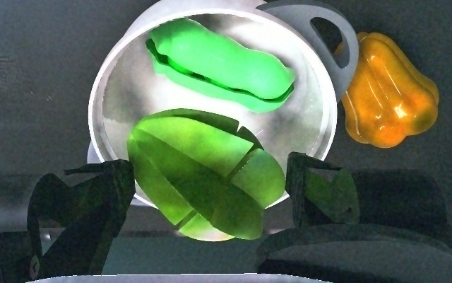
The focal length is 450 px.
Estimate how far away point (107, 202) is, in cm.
15.2
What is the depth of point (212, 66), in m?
0.22
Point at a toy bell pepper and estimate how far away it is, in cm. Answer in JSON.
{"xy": [400, 92], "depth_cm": 22.5}
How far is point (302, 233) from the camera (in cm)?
6.4
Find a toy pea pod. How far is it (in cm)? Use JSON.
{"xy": [258, 66], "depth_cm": 22.7}
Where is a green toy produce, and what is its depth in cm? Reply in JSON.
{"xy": [184, 178], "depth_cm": 15.6}
